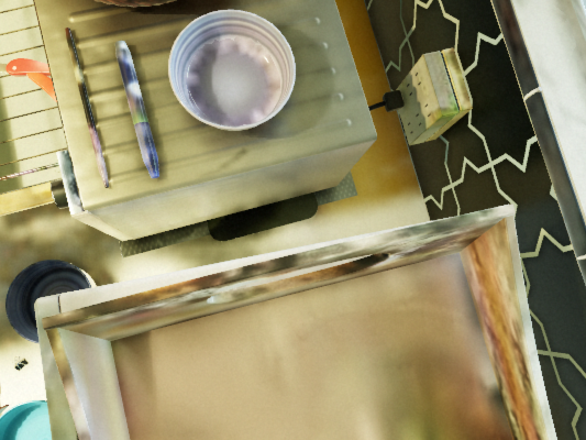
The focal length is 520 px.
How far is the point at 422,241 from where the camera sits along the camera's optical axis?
0.41 m

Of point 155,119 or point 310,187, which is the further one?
point 310,187

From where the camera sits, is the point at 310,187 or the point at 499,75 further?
the point at 310,187

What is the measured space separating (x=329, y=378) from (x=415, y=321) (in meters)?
0.09

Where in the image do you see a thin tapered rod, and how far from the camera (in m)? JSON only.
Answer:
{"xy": [75, 65], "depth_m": 0.506}

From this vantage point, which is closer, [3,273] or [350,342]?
[350,342]

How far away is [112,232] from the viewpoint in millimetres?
625

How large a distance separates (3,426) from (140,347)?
0.38 metres

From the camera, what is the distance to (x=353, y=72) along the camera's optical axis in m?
0.54

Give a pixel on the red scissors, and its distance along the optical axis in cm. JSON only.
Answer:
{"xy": [42, 69], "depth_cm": 61.5}

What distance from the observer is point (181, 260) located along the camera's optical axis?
744mm

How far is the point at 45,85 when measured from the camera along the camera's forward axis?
612 millimetres

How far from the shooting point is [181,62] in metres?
0.50

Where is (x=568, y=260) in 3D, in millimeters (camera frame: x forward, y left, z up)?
(487, -260, -38)

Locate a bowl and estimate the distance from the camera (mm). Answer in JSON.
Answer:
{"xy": [230, 64], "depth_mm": 524}

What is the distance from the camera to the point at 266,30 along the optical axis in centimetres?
50.1

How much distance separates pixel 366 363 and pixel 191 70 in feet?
1.06

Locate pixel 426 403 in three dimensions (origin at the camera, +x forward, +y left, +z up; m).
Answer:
(0.438, -0.113, -0.155)

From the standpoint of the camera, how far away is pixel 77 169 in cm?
49.8

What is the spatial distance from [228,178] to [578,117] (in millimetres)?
334
